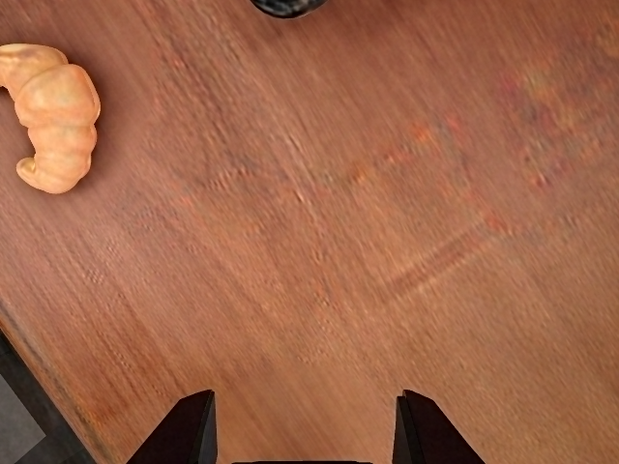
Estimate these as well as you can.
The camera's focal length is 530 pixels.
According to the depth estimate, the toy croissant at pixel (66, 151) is 8.6 inches from the camera.
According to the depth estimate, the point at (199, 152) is 9.2 inches from the camera.
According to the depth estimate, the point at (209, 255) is 9.4 inches from the camera.
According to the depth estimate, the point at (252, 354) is 9.5 inches from the camera.
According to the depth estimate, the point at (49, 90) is 8.2 inches from the camera.
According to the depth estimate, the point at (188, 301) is 9.5 inches from the camera.
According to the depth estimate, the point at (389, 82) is 8.8 inches from the camera.
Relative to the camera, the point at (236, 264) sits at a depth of 9.3 inches.
